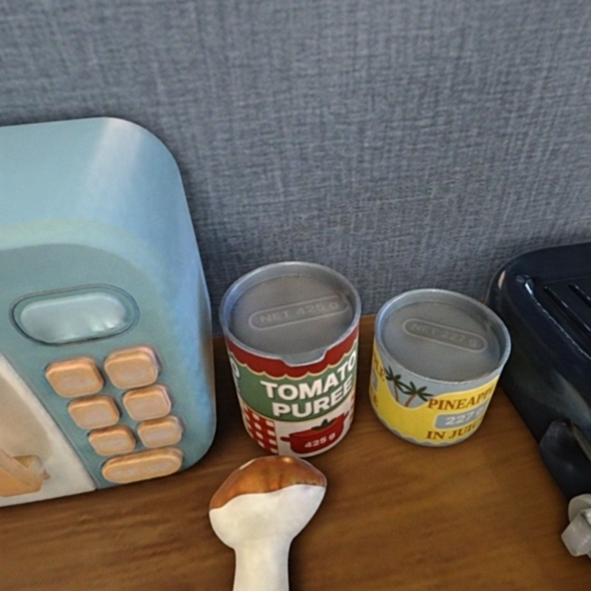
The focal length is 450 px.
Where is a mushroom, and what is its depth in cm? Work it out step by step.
Position in the image: (266, 484)
Endpoints: (210, 503), (295, 535)
Span in the image = sqrt((295 - 210)^2 + (535 - 503)^2) = 91 px
Real span ≈ 3.9 cm
Depth = focal length * real span / span in the image = 450 * 3.9 / 91 = 19.3 cm
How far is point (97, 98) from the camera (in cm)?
21.1
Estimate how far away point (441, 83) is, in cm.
23.0
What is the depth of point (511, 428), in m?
0.247
